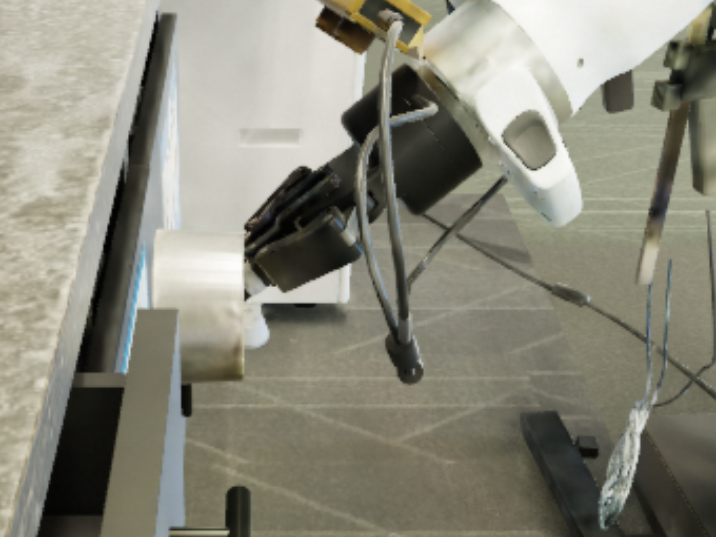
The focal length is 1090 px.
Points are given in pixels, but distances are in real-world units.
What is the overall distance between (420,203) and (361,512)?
1.054m

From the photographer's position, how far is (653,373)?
1963mm

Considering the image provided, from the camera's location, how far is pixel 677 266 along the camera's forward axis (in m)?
2.309

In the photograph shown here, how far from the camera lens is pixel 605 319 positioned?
6.938 feet

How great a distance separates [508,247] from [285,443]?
32.14 inches

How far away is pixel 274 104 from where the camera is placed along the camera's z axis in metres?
1.817

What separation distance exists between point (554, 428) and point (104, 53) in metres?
1.190

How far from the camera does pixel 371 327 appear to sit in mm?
2045

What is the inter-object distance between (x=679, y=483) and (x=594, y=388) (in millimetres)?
392

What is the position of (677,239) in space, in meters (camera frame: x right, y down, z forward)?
(0.678, -0.059, 2.432)

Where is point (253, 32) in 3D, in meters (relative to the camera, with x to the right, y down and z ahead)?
(-0.167, -0.373, 1.757)

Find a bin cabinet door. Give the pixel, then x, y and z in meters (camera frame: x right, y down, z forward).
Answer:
(163, 91), at (-0.207, -0.187, 1.158)

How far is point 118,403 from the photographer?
0.522 m

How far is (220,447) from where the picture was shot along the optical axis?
1.710 meters

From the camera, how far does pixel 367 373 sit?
1.913 m
